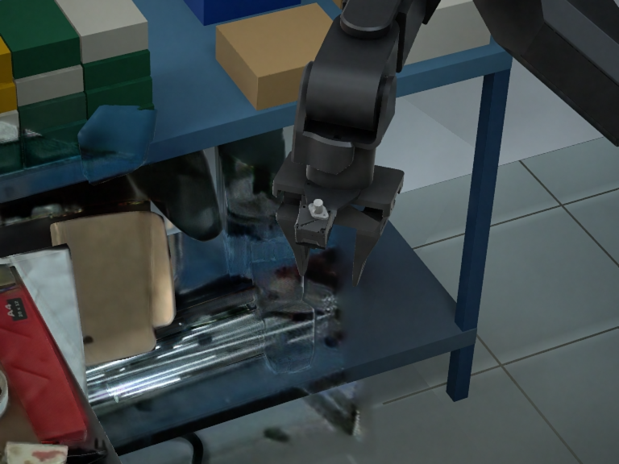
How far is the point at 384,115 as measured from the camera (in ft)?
4.83

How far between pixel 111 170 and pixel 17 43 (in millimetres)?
234

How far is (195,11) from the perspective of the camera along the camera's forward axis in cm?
284.0

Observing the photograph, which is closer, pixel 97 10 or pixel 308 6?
pixel 97 10

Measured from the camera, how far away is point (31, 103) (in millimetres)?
2478

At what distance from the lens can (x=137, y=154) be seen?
2.57 metres

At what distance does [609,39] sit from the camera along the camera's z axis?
163.5 centimetres

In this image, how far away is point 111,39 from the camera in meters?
2.48

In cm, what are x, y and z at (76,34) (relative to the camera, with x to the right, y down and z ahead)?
(-31.8, -27.0, 245.9)

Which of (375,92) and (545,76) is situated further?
(545,76)

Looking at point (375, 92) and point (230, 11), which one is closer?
point (375, 92)

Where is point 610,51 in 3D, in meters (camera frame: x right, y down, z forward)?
(0.272, -0.164, 1.633)

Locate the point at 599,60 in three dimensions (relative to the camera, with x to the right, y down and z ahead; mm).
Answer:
(262, -155, 1632)

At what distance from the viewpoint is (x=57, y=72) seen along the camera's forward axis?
246.8 centimetres

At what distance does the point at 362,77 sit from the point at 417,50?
1.30 metres

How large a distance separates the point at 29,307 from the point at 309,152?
0.68 meters

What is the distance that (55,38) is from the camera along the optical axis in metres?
2.45

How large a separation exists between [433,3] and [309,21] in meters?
1.10

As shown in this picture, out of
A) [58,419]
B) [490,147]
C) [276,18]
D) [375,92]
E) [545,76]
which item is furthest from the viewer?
[490,147]

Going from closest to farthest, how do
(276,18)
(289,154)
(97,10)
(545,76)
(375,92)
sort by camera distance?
(375,92) → (289,154) → (545,76) → (97,10) → (276,18)

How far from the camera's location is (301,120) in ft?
4.88

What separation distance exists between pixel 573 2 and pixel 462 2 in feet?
3.59

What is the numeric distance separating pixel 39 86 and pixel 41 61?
0.120ft
